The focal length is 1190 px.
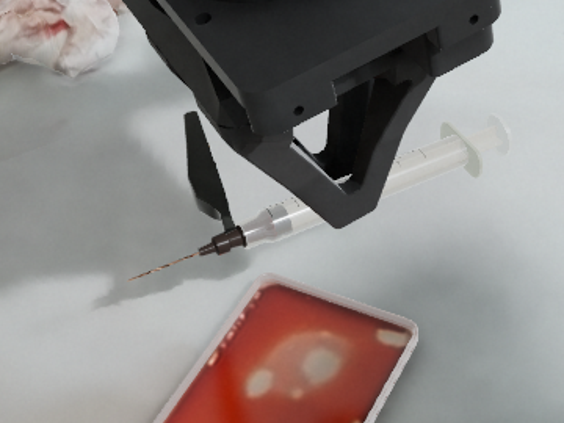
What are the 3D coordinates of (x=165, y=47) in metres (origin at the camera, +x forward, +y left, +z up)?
(0.303, 0.029, 0.041)

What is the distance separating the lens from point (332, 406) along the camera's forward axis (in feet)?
1.226

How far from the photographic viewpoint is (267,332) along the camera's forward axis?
397 millimetres

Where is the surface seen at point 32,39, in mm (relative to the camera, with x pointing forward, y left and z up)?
(510, 105, 73)

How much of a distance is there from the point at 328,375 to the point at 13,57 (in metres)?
0.219

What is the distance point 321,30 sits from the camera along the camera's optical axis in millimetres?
256

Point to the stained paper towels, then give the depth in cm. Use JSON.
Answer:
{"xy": [32, 13], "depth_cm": 50.8}

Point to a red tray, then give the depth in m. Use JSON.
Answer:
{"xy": [298, 411], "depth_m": 0.373}

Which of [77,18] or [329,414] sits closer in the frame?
[329,414]

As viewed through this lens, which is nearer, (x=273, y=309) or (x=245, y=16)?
(x=245, y=16)

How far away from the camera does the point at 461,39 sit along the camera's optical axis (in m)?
0.264

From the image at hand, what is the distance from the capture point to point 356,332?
0.395 m

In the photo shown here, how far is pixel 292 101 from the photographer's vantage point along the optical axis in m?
0.252

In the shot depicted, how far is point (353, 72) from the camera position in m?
0.287

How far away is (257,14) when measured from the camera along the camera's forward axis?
0.264 m

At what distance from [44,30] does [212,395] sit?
201 mm

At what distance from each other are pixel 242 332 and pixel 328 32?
0.164 meters

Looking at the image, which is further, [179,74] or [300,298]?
[300,298]

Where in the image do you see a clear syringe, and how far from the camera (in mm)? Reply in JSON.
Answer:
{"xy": [206, 184], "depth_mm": 358}

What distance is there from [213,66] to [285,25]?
0.018 metres
